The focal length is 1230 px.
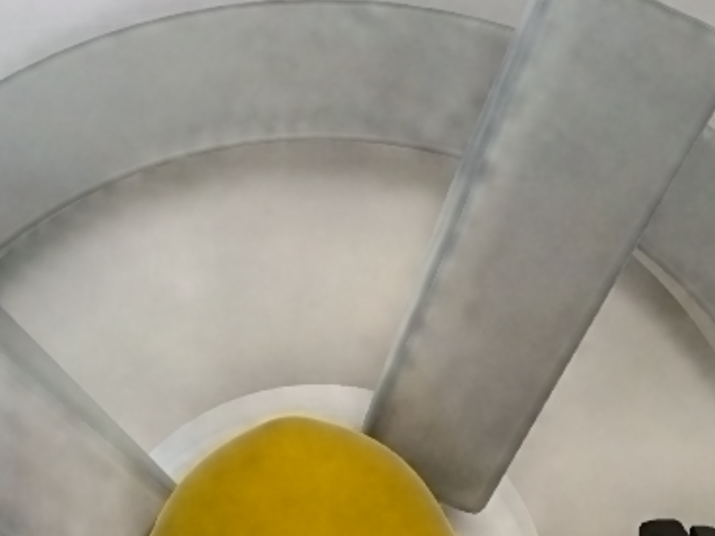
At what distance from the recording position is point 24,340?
114mm

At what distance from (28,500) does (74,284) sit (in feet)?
0.088

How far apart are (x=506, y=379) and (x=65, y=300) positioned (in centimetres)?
4.9

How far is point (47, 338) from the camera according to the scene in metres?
0.131

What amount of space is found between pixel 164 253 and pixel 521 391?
4.2 cm

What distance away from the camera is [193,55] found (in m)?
0.117

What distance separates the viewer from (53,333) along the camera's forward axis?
0.429ft

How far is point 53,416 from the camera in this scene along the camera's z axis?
0.361 feet

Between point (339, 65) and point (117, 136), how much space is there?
0.074ft

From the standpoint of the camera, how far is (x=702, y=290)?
123 millimetres

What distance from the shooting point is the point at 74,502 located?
0.112m

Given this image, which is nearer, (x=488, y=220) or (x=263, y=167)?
(x=488, y=220)

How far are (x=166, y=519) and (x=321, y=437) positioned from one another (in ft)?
0.047

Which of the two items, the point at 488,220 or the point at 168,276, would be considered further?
the point at 168,276

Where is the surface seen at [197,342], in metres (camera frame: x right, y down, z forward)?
(-0.017, 0.008, 0.131)

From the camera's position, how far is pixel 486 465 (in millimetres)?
114

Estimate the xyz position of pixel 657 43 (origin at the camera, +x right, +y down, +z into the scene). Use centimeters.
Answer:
(2.5, -1.9, 10.5)

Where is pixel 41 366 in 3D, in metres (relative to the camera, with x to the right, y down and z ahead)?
(-0.029, 0.009, 0.112)

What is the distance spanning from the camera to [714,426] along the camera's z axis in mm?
136
